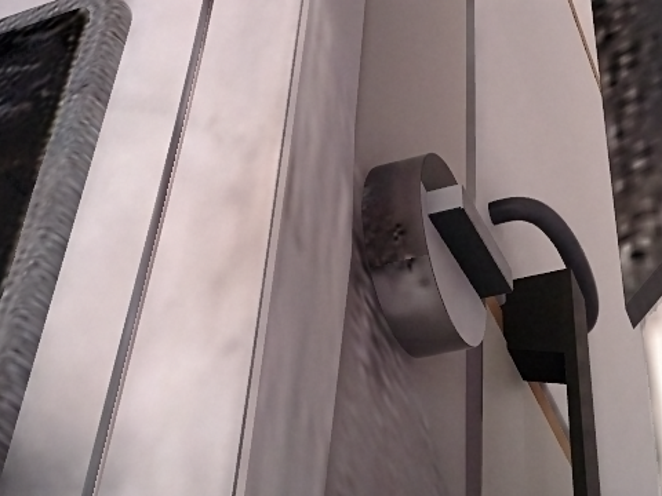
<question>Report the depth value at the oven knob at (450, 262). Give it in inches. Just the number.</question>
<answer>10</answer>
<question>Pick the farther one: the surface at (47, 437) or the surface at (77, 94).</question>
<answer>surface at (77, 94)</answer>
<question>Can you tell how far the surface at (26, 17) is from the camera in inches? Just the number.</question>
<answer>11</answer>
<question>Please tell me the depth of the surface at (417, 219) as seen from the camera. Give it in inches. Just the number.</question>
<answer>10</answer>
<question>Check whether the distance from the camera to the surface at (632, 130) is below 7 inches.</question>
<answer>yes</answer>
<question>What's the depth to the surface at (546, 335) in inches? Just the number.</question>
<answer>13</answer>
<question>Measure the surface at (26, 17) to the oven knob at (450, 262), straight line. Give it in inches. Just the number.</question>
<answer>4</answer>
